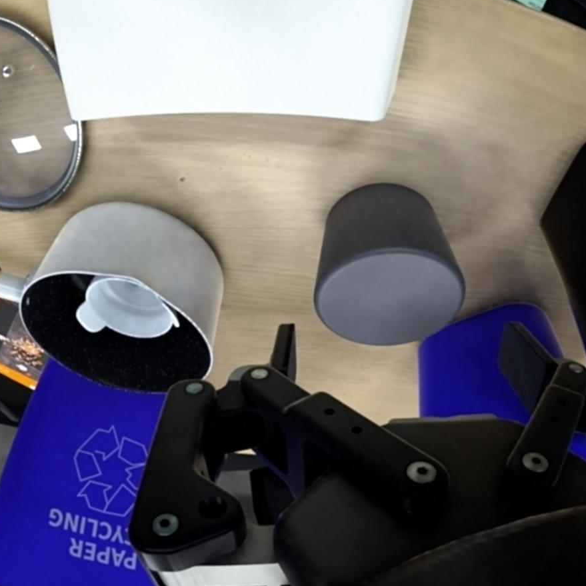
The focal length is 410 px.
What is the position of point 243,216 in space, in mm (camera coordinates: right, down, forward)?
(-38, -58, 309)

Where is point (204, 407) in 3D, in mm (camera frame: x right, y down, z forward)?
(-24, 30, 104)

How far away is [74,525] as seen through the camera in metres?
0.33

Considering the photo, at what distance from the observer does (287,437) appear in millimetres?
99

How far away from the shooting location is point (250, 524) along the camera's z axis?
0.250 feet

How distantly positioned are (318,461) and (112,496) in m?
0.38

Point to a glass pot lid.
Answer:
(13,97)

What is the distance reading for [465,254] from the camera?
0.32m

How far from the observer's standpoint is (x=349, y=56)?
0.16m

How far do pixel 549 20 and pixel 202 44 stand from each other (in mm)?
192

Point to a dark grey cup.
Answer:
[383, 296]

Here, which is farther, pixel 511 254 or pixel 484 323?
pixel 484 323

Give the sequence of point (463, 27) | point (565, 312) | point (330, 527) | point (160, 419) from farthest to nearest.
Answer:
point (565, 312)
point (463, 27)
point (160, 419)
point (330, 527)

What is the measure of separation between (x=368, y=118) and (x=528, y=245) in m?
0.20

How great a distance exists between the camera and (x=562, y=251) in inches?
9.55

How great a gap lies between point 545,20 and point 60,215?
0.38m

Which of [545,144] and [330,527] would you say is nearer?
[330,527]

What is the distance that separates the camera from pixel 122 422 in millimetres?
432

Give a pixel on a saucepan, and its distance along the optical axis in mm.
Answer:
(187, 289), 283 mm

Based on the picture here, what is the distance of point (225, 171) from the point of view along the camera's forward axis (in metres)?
0.28
